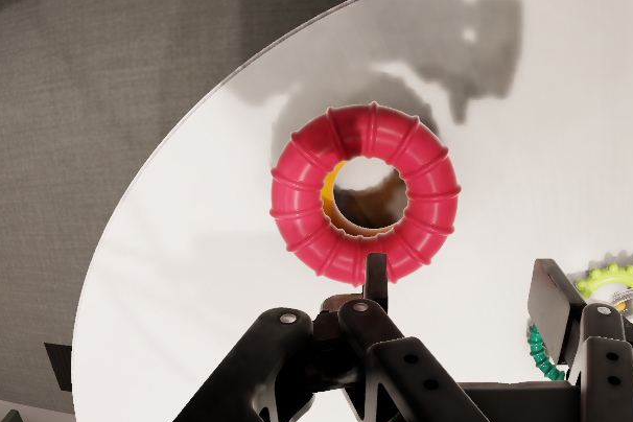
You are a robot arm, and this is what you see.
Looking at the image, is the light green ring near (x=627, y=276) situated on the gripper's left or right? Right!
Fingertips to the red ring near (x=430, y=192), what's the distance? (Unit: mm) approx 64 mm
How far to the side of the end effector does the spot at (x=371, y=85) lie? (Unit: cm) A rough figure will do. Something like 3 cm to the left.
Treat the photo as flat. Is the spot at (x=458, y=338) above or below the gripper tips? In the photo, the spot at (x=458, y=338) is below the gripper tips.
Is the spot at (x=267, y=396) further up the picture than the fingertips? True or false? False.
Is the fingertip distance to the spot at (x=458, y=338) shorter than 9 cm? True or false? false
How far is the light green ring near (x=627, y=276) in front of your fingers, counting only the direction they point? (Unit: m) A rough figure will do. Around 0.10 m forward.
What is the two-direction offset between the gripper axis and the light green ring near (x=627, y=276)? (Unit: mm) Move 130 mm to the right and 49 mm down.
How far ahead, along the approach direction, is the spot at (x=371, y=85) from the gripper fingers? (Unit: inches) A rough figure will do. 4 in along the approach axis.
